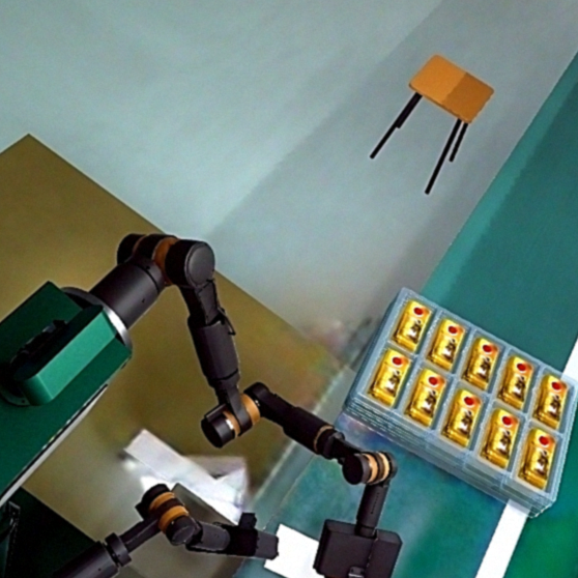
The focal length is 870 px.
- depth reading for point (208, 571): 186 cm
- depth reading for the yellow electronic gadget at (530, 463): 194 cm
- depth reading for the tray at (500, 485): 191 cm
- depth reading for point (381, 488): 155 cm
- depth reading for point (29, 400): 107 cm
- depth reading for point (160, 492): 145 cm
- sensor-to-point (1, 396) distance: 121 cm
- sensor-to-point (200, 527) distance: 145 cm
